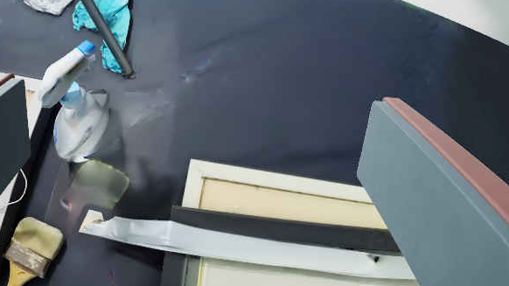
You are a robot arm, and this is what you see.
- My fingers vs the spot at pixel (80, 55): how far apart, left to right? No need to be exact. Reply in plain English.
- The lateral move that lines the hand up with the spot at pixel (80, 55) is 5 in left.
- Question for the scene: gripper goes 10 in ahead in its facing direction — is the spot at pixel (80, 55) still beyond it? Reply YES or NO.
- YES
